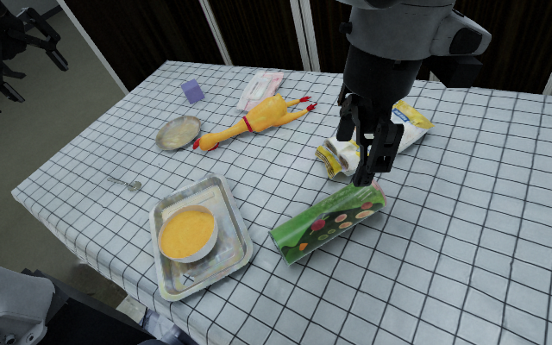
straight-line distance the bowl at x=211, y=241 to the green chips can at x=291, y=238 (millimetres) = 151
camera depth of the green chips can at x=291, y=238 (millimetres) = 507
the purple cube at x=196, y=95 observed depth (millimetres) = 951
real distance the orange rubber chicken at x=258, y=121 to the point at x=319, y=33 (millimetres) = 519
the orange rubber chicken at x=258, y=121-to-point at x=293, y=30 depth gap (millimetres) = 313
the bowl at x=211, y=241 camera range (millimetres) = 561
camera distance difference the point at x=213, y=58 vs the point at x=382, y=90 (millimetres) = 1176
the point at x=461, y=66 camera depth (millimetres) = 295
